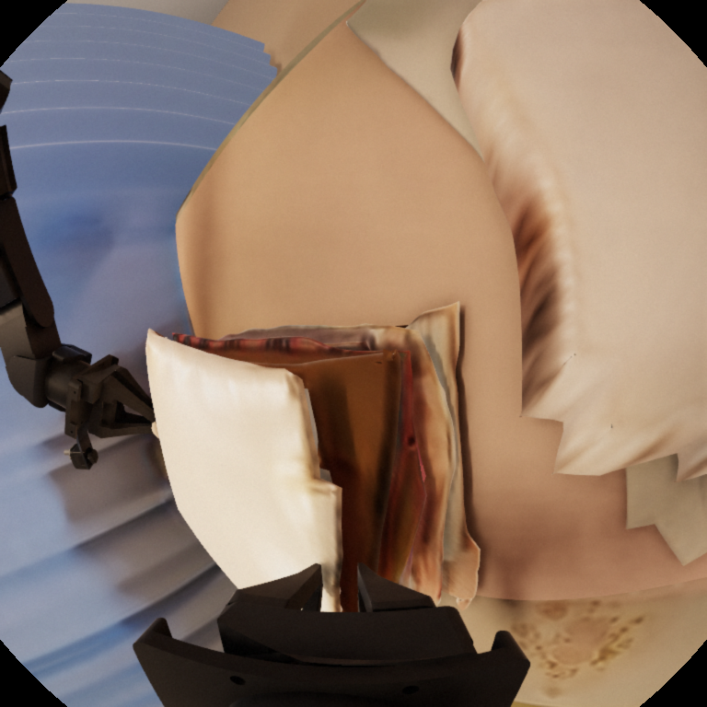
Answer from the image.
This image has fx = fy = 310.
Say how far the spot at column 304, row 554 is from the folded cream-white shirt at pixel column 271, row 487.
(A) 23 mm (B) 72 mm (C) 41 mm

(C)

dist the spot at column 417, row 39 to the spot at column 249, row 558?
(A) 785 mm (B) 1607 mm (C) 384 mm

(C)

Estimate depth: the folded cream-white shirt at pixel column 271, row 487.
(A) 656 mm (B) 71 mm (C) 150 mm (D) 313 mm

(C)

